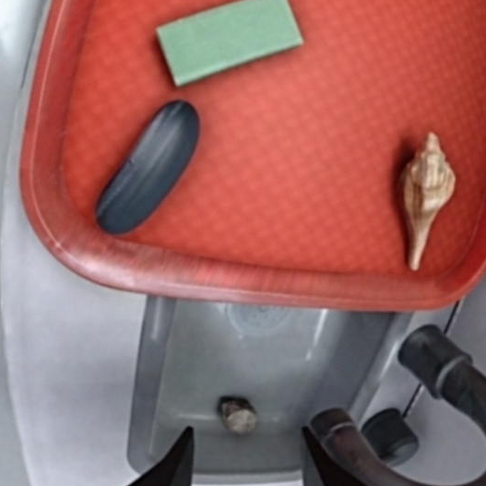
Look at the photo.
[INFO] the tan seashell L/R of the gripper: right
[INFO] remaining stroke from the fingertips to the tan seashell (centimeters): 3.2
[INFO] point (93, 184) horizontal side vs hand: left
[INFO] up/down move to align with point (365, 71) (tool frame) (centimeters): up 17.6
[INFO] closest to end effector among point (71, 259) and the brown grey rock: point (71, 259)
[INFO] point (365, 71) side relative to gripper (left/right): right
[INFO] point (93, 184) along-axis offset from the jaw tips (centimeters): 1.9
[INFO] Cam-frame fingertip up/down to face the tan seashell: up
